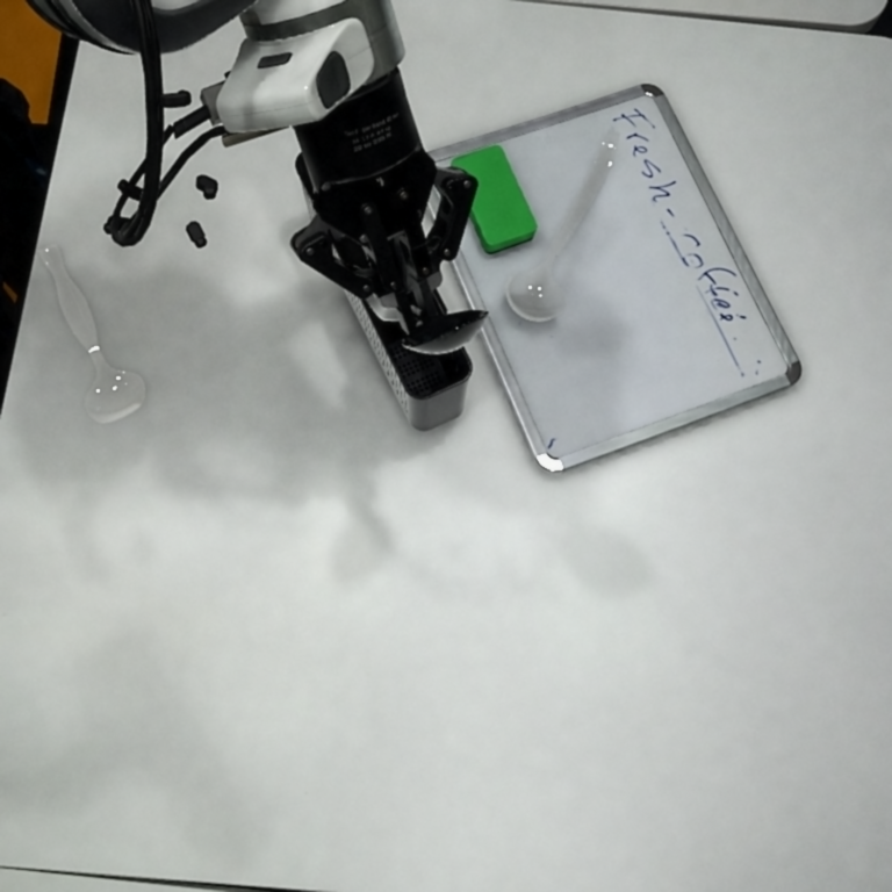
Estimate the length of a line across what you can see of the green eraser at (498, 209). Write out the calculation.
Real size ~ 10.5 cm
Endpoints: (473, 152), (514, 246)
Size in the image = sqrt((514 - 473)**2 + (246 - 152)**2) = 103 px
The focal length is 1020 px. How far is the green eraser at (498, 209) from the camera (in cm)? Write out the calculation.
Depth = focal length * real size / size in the image = 1020 * 10.5 / 103 = 104.0 cm
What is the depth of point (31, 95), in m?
1.891
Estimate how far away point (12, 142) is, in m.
1.128
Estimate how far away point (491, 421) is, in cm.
98.8
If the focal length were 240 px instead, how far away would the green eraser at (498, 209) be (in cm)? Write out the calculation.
Depth = focal length * real size / size in the image = 240 * 10.5 / 103 = 24.5 cm
